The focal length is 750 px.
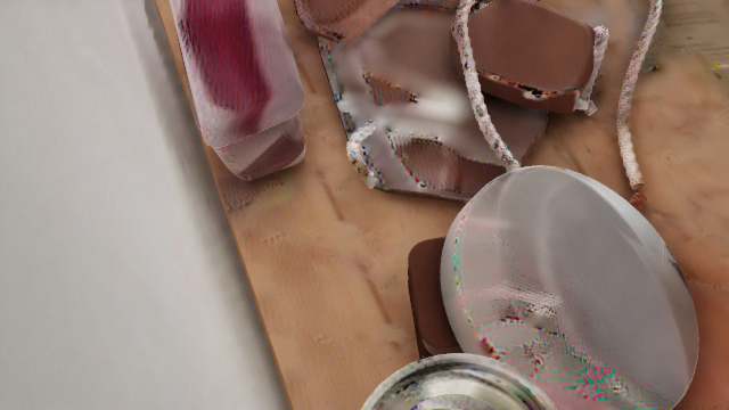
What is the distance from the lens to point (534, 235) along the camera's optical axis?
30.7cm

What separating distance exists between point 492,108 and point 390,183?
66 millimetres

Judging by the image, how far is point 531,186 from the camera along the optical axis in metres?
0.319

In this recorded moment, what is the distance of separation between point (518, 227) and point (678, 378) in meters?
0.087

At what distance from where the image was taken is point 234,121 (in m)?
0.349

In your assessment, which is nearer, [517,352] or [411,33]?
[517,352]

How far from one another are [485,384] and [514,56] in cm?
24.6

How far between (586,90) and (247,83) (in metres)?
0.165

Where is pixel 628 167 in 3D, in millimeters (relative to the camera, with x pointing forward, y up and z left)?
(360, 18, -128)

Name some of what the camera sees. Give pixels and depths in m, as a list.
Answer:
- white twisted rope (629, 160): 0.362 m

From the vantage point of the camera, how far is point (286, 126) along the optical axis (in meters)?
0.370

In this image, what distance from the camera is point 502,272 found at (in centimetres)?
29.4

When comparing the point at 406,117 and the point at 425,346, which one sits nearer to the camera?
the point at 425,346

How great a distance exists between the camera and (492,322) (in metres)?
0.282

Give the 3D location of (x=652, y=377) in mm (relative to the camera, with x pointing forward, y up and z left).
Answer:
(294, -68, -113)

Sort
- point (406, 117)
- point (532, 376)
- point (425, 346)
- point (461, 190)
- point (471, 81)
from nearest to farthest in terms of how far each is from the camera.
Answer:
1. point (532, 376)
2. point (425, 346)
3. point (471, 81)
4. point (461, 190)
5. point (406, 117)

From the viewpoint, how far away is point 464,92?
1.297ft

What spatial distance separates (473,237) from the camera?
0.975 feet
